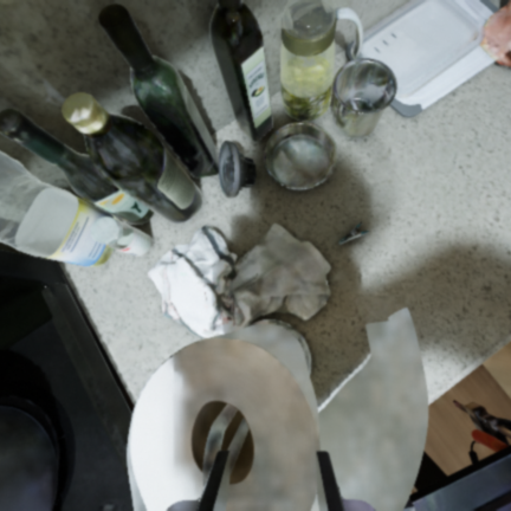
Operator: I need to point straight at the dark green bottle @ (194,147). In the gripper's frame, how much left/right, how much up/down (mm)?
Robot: left 133 mm, up 299 mm
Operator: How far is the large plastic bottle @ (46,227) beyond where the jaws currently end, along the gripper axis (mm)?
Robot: approximately 222 mm
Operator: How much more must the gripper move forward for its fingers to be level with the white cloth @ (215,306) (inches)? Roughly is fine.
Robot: approximately 11 in
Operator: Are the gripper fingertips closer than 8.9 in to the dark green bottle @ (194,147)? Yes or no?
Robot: no
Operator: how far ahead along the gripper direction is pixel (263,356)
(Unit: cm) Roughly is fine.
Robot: approximately 4 cm
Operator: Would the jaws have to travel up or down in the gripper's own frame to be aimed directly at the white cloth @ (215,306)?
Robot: up
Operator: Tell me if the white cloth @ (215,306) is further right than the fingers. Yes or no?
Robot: no
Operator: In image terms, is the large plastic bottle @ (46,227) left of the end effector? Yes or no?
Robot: yes
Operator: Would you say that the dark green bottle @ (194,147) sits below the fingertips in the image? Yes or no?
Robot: no
